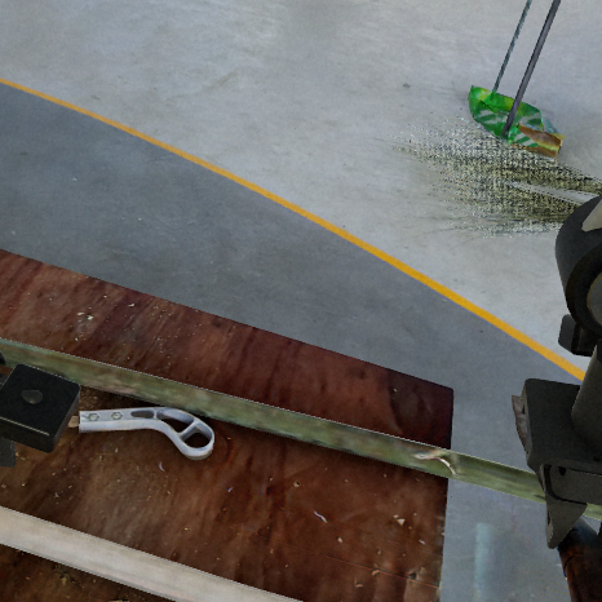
Looking through the camera, the long green bamboo pole at (212, 408) is about 62 cm away.
Looking through the camera, the surface at (363, 373) is about 74 cm away.
Looking through the camera, the saw at (87, 425) is about 59 cm away.
Looking through the camera, the surface at (345, 385) is about 72 cm away.
Looking through the camera, the long pale pole at (217, 591) is about 47 cm away.
